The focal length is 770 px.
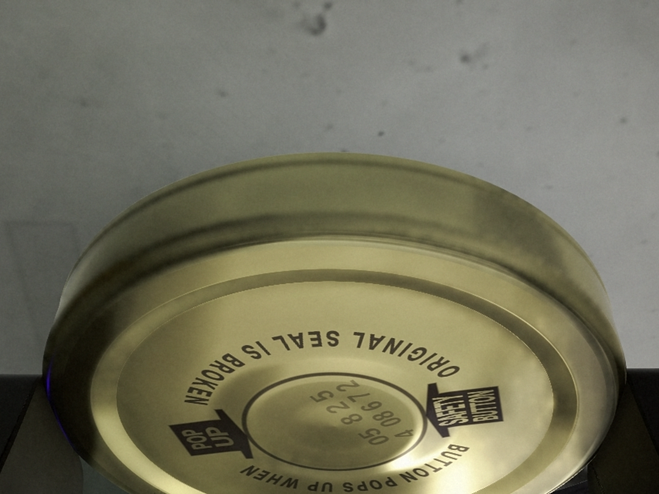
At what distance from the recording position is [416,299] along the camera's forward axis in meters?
0.073

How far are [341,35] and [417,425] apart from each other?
93mm

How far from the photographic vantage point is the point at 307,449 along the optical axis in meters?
0.093

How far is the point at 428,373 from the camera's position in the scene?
8.2 cm

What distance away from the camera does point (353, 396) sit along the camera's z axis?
8.5cm

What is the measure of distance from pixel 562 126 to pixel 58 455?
0.130 meters

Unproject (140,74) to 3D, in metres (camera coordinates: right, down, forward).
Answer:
(-0.040, -0.036, 0.161)

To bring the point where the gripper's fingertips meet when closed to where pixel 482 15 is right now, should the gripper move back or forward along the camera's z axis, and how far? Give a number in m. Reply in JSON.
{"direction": "forward", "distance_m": 0.056}

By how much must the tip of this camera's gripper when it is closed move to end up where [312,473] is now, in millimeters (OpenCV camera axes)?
(-3, 10, 1)

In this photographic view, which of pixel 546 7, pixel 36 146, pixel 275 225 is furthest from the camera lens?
pixel 36 146

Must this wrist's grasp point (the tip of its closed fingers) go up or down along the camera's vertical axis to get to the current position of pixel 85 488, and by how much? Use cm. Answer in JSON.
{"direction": "down", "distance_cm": 3.0}

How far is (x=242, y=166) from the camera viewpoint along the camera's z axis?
0.072m

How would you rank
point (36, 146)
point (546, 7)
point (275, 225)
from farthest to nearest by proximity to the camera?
point (36, 146) → point (546, 7) → point (275, 225)

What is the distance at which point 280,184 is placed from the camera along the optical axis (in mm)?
69

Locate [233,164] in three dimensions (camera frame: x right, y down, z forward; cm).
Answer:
(-0.9, -0.8, 7.3)

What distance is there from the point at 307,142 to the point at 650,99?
0.077 m

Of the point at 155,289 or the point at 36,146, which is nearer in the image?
the point at 155,289

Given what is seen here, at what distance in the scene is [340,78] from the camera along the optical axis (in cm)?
16.3

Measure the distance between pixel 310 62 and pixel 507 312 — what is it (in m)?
0.100

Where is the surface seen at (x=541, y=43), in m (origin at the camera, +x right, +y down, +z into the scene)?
(0.044, -0.042, 0.158)

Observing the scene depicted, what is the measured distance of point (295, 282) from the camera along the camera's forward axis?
7.2 cm

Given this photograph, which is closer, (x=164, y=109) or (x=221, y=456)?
(x=221, y=456)

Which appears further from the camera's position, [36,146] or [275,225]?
[36,146]

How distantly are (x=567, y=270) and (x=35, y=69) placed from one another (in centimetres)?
12.7

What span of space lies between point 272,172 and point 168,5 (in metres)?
0.093

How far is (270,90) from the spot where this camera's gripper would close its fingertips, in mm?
86

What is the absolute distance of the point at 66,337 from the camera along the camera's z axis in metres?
0.078
